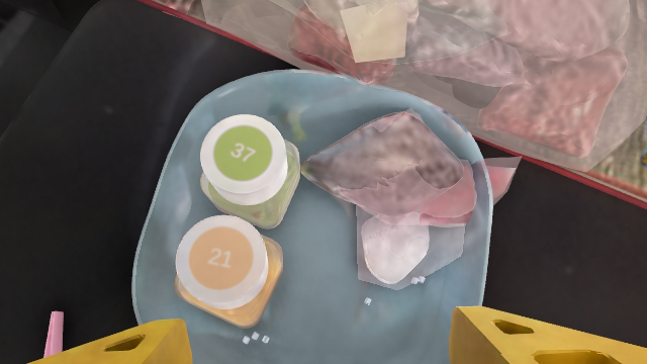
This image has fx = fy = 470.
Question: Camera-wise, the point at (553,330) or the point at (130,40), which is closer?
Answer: point at (553,330)

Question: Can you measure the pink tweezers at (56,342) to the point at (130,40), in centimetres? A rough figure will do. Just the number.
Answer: 15

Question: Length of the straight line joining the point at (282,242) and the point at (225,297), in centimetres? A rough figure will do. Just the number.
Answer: 7

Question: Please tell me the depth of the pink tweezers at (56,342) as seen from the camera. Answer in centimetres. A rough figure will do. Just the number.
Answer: 19

